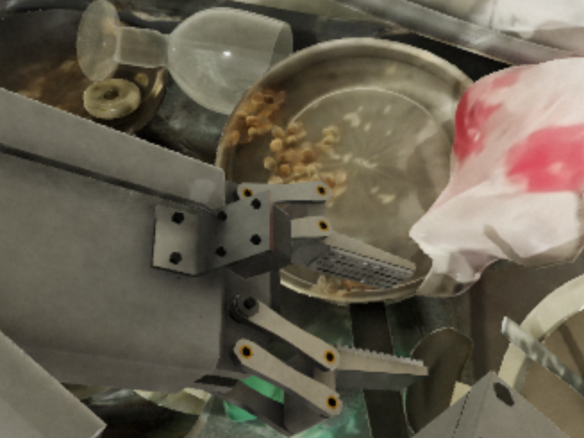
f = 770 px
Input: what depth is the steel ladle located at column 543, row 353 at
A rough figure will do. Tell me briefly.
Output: Looks like 40 cm.
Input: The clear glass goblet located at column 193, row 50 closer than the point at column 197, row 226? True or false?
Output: False
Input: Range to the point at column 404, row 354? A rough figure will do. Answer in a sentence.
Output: It's about 59 cm away.
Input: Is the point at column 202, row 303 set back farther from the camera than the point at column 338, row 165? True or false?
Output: False
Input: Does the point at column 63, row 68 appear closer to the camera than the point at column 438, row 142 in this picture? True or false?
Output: False
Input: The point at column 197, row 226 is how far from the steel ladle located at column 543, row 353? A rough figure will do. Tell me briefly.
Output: Just about 20 cm.
